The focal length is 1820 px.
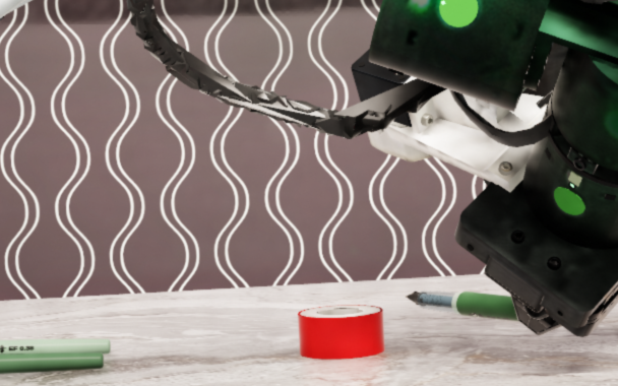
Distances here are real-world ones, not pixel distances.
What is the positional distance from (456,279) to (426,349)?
0.310 m

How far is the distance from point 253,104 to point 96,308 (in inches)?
24.72

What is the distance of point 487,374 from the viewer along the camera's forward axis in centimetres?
97.6

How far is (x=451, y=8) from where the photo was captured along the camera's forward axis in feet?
2.153

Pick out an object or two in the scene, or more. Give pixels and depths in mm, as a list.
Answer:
- green pen [489, 307]: 842 mm

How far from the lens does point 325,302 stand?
4.197ft

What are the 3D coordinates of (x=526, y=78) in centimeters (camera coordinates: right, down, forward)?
(8.0, -4.2, 67.1)

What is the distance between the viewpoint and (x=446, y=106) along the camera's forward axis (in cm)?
76.3

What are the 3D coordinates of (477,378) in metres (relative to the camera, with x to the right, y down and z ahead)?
(0.089, 0.098, 0.966)

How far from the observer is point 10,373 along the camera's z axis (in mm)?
1048

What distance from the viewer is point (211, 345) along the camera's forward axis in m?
1.114

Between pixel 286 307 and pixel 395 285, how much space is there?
11.8cm

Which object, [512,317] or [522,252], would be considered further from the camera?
[512,317]

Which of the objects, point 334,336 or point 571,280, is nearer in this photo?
point 571,280

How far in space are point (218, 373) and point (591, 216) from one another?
364 mm

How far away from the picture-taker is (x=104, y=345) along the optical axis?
109.9cm

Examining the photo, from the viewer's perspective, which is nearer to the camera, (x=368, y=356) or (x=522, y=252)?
(x=522, y=252)

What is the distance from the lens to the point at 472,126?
760 mm
